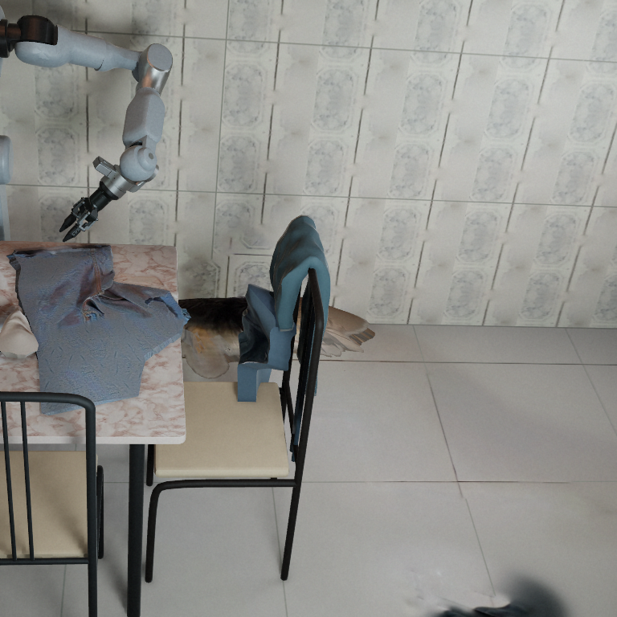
- Distance of the dark blue hanging cloth at [272, 343] relative to the blue grey garment at [110, 344]? Use metres. Digits only.
= 0.46
- Looking at this photo, what's the depth of the blue grey garment at [110, 344]? Use metres. Digits only.
= 2.76
- camera to the black chair at [245, 426] distance pls
Use metres. Digits only.
= 3.06
- camera to the dark blue hanging cloth at [272, 343] distance pls
Use metres. Digits only.
= 2.98
- If you measured from the camera, would the spot at pixel [601, 19] or the spot at pixel [145, 294] be closer?
= spot at pixel [145, 294]
- How far is the spot at pixel [429, 305] from where the picture was taken? Use metres. Digits only.
= 4.23
- Guess how far the spot at pixel [474, 174] is from the lens. Use metres. Digits only.
= 3.90
